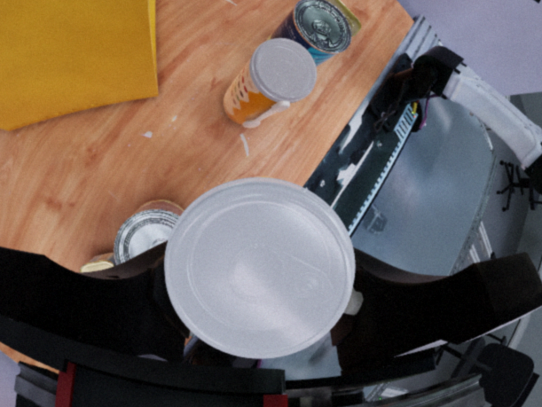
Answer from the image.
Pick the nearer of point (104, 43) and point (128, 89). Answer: point (104, 43)
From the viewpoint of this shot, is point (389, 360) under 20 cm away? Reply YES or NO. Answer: YES
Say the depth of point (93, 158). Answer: 29 cm
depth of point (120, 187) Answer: 31 cm
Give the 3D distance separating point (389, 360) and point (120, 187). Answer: 35 cm
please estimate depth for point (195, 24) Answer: 31 cm
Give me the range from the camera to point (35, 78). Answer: 14 cm
